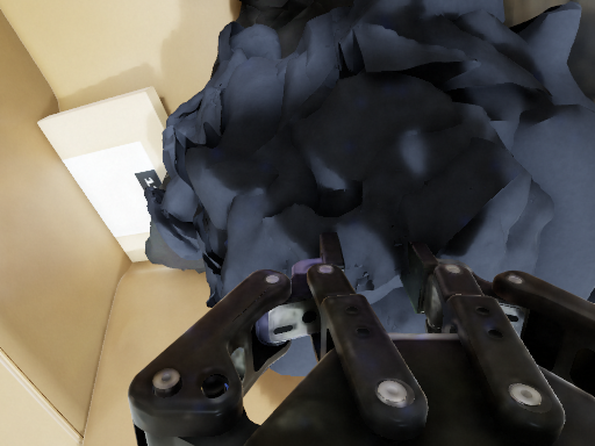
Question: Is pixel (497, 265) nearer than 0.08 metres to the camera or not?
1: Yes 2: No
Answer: 2

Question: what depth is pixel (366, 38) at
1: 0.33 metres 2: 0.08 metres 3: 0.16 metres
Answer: 3

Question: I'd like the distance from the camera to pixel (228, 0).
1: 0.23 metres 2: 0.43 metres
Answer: 2

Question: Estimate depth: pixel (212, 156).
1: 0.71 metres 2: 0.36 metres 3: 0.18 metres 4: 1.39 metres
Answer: 3

